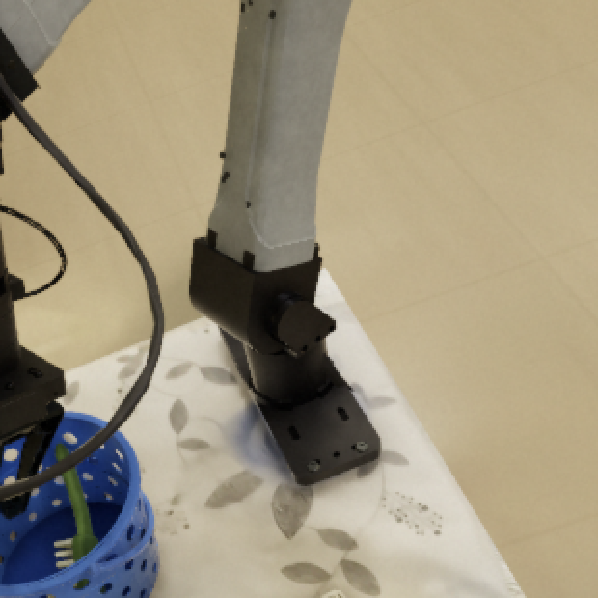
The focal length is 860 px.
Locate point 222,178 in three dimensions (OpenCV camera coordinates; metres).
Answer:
(-0.052, -0.076, 0.593)

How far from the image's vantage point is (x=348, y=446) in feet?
2.130

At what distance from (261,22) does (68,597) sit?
0.366 m

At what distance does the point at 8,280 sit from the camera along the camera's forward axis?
46.4cm

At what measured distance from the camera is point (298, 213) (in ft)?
1.939

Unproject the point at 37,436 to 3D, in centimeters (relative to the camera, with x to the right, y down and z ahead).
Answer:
(-15.4, 8.0, 49.1)

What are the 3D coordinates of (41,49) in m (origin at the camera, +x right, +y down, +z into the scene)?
(-0.121, -0.114, 0.419)

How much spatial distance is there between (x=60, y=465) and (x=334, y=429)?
1.089 feet

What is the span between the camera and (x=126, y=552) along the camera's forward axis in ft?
1.783

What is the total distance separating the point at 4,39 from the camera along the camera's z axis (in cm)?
40.2

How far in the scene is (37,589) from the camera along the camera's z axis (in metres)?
0.493

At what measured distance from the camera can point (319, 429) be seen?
66.6 cm

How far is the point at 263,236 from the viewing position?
57.8cm

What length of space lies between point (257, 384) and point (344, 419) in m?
0.073

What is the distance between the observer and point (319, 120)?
575 millimetres
